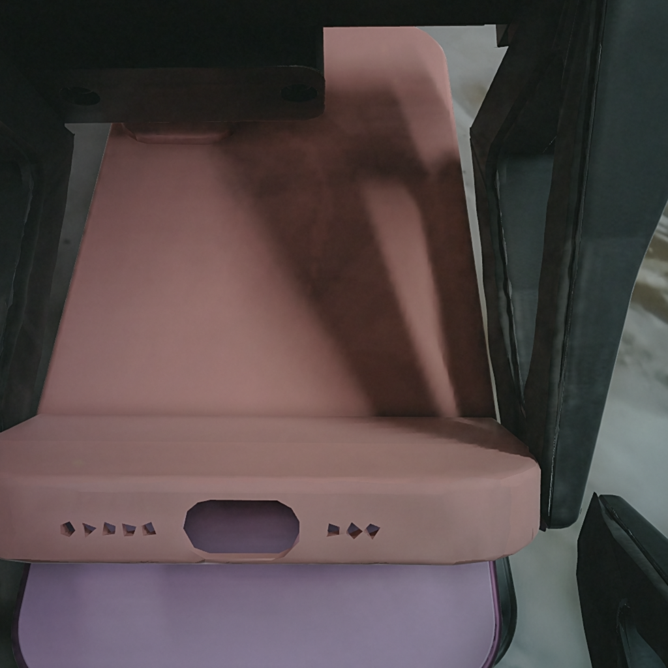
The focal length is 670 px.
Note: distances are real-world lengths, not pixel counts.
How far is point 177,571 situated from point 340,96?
105 mm

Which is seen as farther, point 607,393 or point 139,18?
point 139,18

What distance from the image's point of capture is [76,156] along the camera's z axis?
0.577 ft

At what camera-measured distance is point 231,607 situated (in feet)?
0.32

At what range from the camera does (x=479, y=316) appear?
0.12m

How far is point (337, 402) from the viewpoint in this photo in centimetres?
11.0

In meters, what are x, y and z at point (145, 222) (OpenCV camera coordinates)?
(-0.036, -0.022, 0.129)

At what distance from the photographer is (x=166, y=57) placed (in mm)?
114

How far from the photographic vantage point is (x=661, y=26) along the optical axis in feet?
0.23

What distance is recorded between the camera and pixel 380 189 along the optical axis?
0.444 feet

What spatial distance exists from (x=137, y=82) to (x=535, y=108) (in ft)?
0.22

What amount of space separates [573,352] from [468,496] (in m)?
0.02

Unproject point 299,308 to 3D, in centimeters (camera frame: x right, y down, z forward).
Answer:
(-0.6, -0.5, 12.0)

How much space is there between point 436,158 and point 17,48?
80 mm

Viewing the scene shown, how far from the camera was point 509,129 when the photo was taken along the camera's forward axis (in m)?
0.11

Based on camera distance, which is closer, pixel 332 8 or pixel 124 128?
pixel 332 8
